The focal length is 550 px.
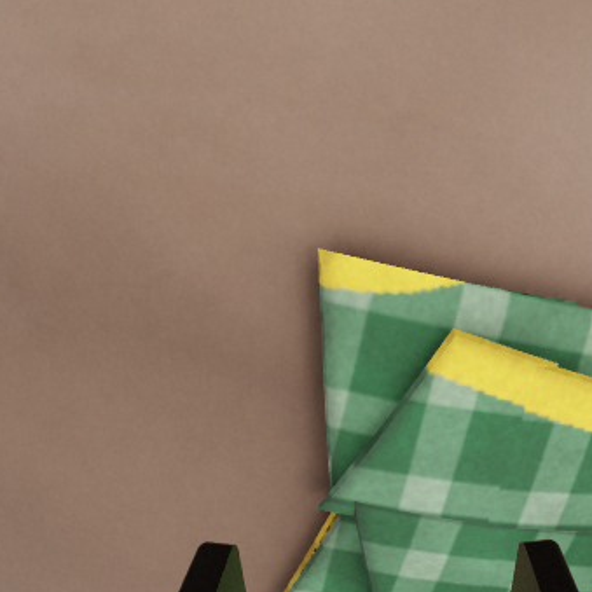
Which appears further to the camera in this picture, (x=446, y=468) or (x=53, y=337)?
(x=53, y=337)

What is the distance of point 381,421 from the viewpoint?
16.7cm

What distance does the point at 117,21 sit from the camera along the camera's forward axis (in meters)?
0.157

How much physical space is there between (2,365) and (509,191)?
0.640 ft

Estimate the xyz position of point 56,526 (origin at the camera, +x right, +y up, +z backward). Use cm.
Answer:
(-10.7, -10.5, -21.9)

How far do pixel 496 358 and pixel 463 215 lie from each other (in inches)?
1.70

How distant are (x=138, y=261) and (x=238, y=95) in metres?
0.062

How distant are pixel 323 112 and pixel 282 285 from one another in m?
0.054

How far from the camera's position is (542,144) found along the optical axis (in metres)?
0.145

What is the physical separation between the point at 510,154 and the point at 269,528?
0.510ft

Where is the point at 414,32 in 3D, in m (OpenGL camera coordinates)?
(0.033, 0.075, -0.143)

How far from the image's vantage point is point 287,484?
0.623 ft

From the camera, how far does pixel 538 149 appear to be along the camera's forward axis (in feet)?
0.478

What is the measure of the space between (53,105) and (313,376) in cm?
12.4

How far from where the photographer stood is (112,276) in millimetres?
180

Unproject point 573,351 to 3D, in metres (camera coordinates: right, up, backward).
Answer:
(0.082, -0.019, -0.151)

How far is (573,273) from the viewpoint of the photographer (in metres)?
0.154

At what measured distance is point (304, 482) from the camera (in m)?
0.189

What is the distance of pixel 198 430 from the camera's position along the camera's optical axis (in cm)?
19.0
